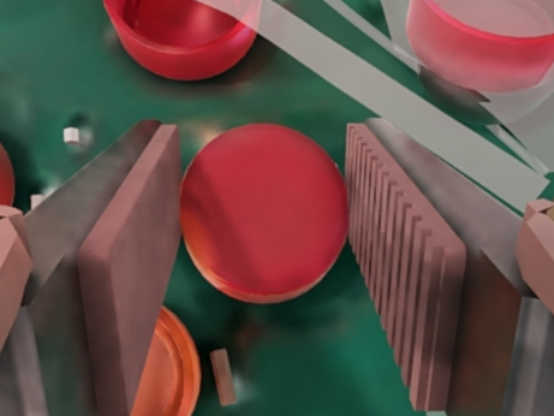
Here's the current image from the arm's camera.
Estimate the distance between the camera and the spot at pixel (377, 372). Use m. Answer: 0.118 m.
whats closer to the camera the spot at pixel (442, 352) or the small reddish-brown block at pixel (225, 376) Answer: The spot at pixel (442, 352).
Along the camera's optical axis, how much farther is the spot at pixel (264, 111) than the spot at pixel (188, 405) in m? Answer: 0.031 m.
